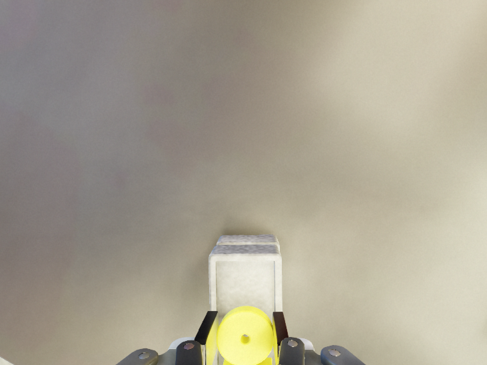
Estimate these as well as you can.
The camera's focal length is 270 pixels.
is it lined up with the grey block at x=242, y=241 within 3 centimetres or not
Yes or no? No.
Determine the axial distance between the fingertips and the grey block at x=242, y=241. Report lengths in centimetres. Answer in a sentence. In the gripper's forward direction, the gap from the tips to the grey block at x=242, y=241 measures 3.8 centimetres.
